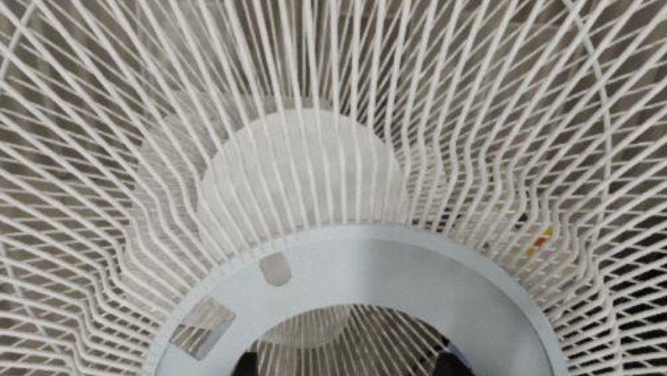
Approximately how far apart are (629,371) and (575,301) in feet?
0.098

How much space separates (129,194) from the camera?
85 mm

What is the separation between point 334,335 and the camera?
21.6cm

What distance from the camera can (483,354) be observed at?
0.093 meters

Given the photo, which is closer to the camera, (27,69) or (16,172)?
(27,69)

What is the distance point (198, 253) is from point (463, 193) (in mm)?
142

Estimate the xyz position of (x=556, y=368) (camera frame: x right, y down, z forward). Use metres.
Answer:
(0.044, 0.037, 0.093)

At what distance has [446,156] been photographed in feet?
1.261

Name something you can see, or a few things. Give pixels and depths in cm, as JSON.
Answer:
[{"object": "white wire fan guard", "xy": [364, 268], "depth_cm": 8.7}]

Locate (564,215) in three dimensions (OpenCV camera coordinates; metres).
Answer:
(0.047, 0.006, 0.097)

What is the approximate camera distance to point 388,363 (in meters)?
0.469

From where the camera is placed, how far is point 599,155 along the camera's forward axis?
40.9 cm

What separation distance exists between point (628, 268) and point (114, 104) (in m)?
0.496

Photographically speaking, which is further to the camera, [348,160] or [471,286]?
[348,160]

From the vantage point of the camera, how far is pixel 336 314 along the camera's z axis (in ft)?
0.693

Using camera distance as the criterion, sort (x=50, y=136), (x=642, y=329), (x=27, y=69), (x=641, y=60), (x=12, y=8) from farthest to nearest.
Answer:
1. (x=641, y=60)
2. (x=50, y=136)
3. (x=12, y=8)
4. (x=642, y=329)
5. (x=27, y=69)

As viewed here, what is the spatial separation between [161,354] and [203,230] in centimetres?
2.8

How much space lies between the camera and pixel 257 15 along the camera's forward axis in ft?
0.262
